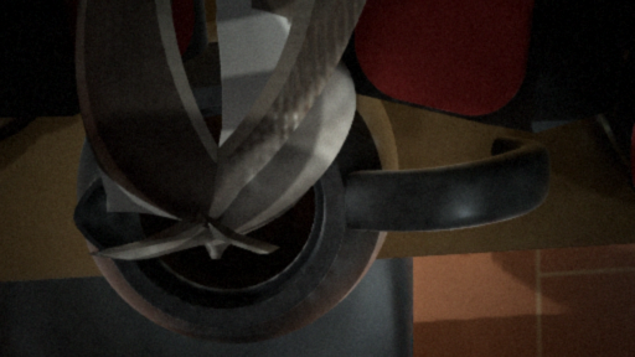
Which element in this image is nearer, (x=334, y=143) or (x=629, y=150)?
(x=334, y=143)

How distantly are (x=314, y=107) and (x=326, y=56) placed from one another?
29 millimetres

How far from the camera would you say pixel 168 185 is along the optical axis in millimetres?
84

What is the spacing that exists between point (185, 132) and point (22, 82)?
57mm

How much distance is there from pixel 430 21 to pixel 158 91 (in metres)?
0.05

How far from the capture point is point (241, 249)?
37.9cm

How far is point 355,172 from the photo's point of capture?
25.9 cm

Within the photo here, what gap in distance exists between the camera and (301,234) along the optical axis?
0.38m

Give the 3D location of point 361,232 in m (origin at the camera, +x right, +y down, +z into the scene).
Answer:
(0.017, 0.020, 0.269)

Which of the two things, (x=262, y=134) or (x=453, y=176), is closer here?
(x=262, y=134)

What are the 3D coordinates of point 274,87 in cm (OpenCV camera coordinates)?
(-0.5, -1.0, 8.2)

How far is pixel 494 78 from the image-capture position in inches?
4.39

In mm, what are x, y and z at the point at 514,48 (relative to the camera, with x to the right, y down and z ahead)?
(30, -19, 108)

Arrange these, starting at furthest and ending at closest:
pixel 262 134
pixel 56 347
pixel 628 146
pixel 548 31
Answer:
pixel 56 347 > pixel 628 146 > pixel 548 31 > pixel 262 134

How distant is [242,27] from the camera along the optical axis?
17.9 centimetres

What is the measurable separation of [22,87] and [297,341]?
1.945ft

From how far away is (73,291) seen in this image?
674 millimetres

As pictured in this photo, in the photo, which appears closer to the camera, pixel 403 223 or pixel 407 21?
pixel 407 21

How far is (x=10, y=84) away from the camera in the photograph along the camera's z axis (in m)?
0.12

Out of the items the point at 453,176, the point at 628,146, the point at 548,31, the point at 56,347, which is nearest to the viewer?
the point at 548,31

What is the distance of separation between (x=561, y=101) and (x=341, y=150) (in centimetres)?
14.7

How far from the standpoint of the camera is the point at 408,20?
116mm

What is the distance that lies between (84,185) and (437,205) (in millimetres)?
131
